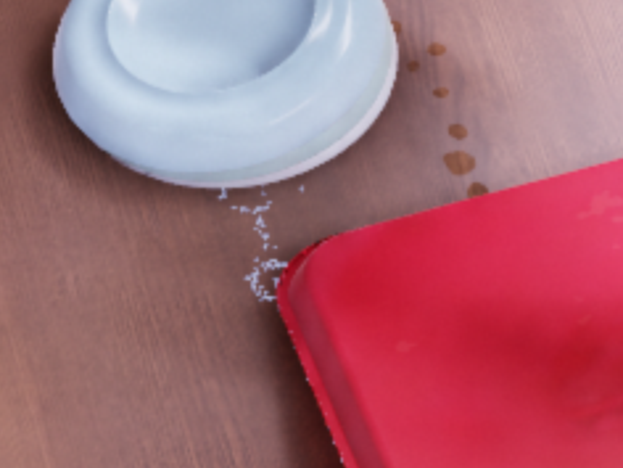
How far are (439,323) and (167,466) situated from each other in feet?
0.52

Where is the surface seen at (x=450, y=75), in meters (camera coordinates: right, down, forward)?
(0.076, -0.087, 2.882)

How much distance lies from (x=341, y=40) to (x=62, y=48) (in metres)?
0.16

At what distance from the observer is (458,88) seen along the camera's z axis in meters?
2.88

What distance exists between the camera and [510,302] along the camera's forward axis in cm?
272.2

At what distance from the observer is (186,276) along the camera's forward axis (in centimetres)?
279.8

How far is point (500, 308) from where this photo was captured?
2.72 meters

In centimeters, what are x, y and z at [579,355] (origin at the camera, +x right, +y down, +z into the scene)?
(13.7, 6.2, 268.4)

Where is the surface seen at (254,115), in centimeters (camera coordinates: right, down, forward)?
(-3.0, -6.4, 281.5)

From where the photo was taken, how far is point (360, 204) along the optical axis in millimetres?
2824

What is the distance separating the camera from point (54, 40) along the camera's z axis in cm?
291.6

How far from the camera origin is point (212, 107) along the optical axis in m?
2.82

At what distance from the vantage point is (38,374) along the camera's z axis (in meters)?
2.76

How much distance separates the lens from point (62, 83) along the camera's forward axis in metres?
2.87
